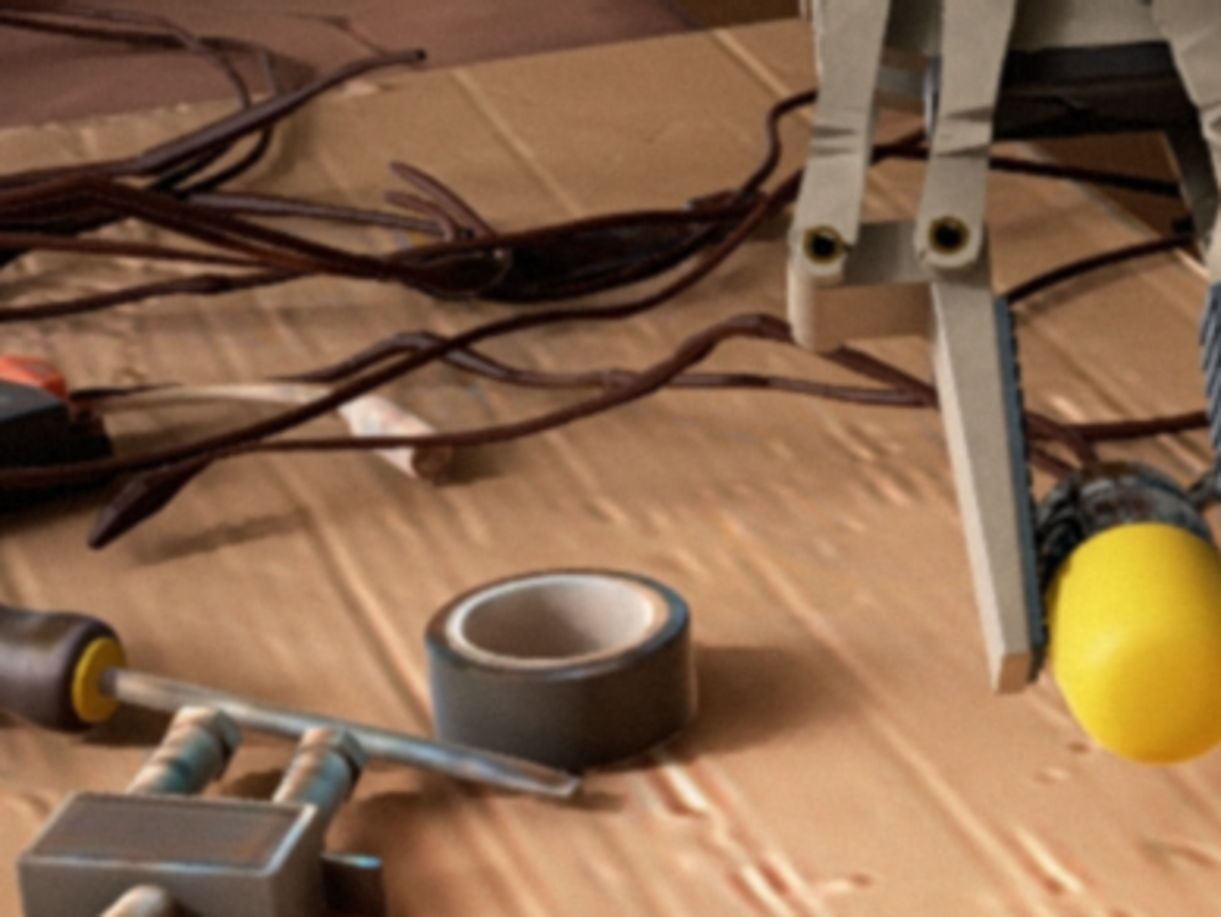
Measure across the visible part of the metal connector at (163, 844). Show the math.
Real span ≈ 4.5 cm
Opposite edges: (16, 865), (331, 822)
Apparent span = √((331 - 16)² + (865 - 822)²) = 318 px
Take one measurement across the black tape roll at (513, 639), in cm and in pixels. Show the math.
Real span ≈ 4.1 cm
Opposite edges: (430, 682), (693, 658)
Apparent span = √((693 - 430)² + (682 - 658)²) = 264 px
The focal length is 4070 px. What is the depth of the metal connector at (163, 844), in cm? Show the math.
Distance = focal length × real span / apparent span = 4070 × 4.5 / 318 = 57.6 cm
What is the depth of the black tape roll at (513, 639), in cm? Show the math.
Distance = focal length × real span / apparent span = 4070 × 4.1 / 264 = 63.2 cm
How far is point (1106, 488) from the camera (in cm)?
60.5
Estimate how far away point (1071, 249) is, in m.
0.85
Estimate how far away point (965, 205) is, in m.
0.60
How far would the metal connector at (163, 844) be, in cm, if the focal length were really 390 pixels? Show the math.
Distance = focal length × real span / apparent span = 390 × 4.5 / 318 = 5.5 cm
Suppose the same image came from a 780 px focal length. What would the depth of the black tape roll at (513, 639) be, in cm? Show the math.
Distance = focal length × real span / apparent span = 780 × 4.1 / 264 = 12.1 cm
